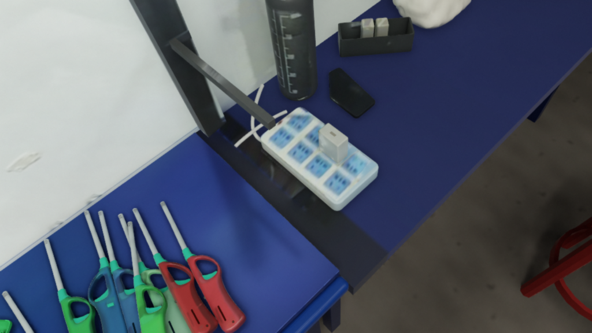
**Question:** distance camera the point at (278, 77)
I need it in cm.
**Answer:** 86.5

**Question:** Seen from the camera, which is farther off, the large dark water bottle at pixel (298, 73) or the green lighter at pixel (157, 318)?
**Answer:** large dark water bottle

**Question:** From this vantage point, how far off is the flat black case at pixel (356, 102), in cm?
**Answer:** 87.1

**Question:** What's the 3D distance the white power strip at pixel (297, 146) to the red lighter at pixel (195, 309), in cm?
**Answer:** 33.8

